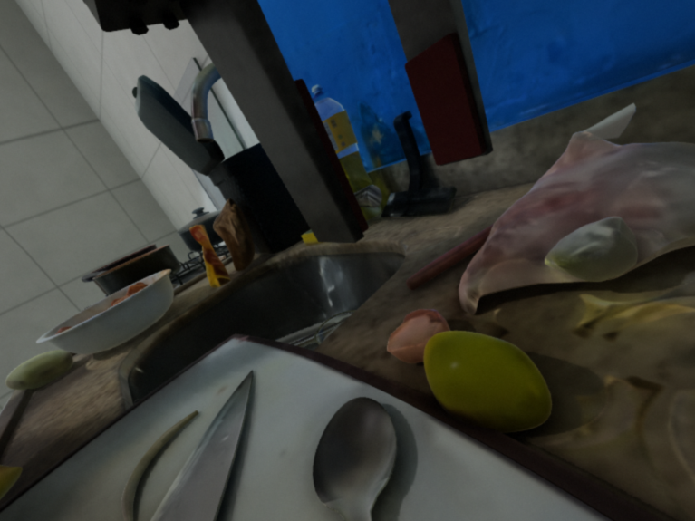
Nearer to camera: pixel (128, 279), or the metal spoon at pixel (370, 452)?
The metal spoon at pixel (370, 452)
Quick check: how far is the yellow-green fruit at pixel (510, 396) from pixel (249, 188)? In cm, please.
57.8 cm
Can you see whether the yellow-green fruit at pixel (510, 396) or pixel (288, 381) is farther from the camera?
Pixel (288, 381)
Which is closest to the camera between pixel (254, 406) and pixel (467, 132)?
Pixel (467, 132)
Depth of pixel (275, 407) from the viewer? In cm, please.
19.4 cm
Tell me whether pixel (122, 516) is closer to the camera than pixel (249, 188).
Yes
If you measured straight from the metal spoon at pixel (370, 452) to pixel (288, 381) with a ruler, what would you get? In cm, please.
9.5 cm
